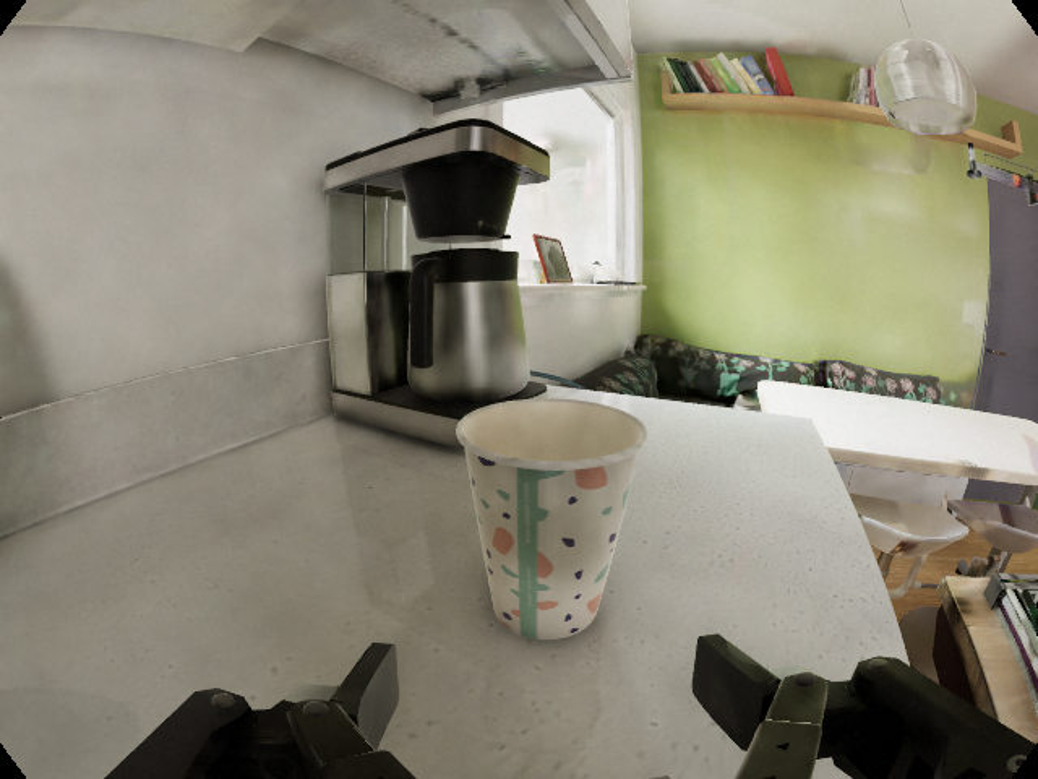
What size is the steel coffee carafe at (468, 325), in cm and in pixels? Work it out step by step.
Actual span ≈ 16.5 cm
Opposite edges: (468, 251), (468, 402)
Span in the image = 402 - 251 = 151 px
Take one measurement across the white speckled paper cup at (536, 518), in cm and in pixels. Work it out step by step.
Actual span ≈ 7.1 cm
Opposite edges: (478, 531), (627, 499)
Span in the image = √((627 - 478)² + (531 - 499)²) = 152 px
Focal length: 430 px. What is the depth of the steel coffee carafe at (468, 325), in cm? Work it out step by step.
Distance from the camera = focal length · actual span / span in the image = 430 · 16.5 / 151 = 47.0 cm
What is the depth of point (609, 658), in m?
0.184
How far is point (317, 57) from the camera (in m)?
0.439
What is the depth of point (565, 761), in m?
0.127
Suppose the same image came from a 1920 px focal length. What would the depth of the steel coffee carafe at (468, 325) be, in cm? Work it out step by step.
Distance from the camera = focal length · actual span / span in the image = 1920 · 16.5 / 151 = 209.8 cm
